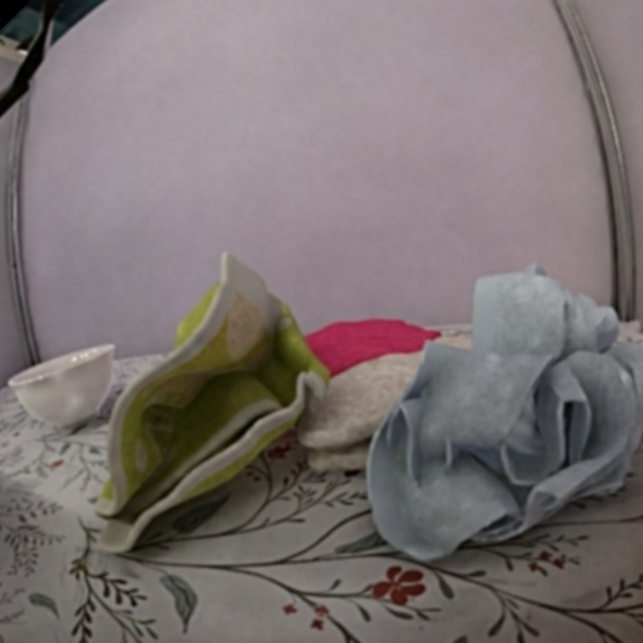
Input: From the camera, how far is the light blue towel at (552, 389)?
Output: 3.5 in
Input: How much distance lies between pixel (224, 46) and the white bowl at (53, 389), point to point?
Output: 22.4 in
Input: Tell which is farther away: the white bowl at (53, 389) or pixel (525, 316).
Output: the white bowl at (53, 389)
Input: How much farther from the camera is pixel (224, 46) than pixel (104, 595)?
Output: 13.9 in
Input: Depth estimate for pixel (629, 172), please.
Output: 11.8 in
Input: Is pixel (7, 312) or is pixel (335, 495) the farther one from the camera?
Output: pixel (7, 312)
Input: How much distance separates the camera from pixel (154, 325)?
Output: 21.5 in
